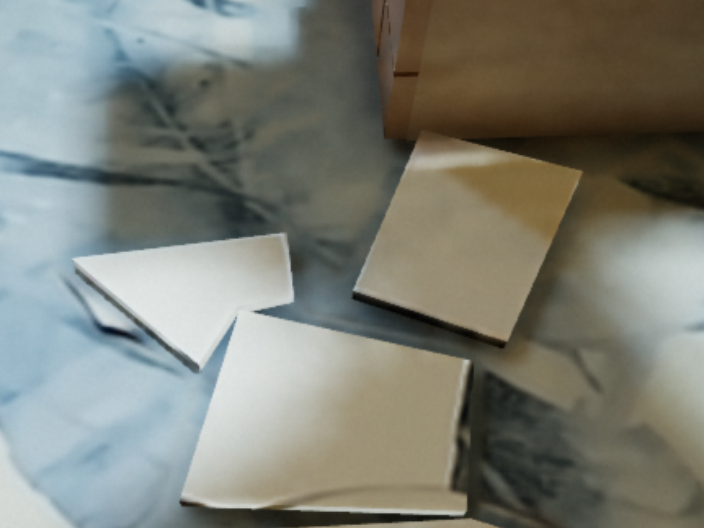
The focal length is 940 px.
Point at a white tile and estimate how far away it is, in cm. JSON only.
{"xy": [157, 288], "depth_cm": 21.2}
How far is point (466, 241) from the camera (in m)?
0.22
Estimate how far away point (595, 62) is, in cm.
20.8
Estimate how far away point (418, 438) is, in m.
0.20
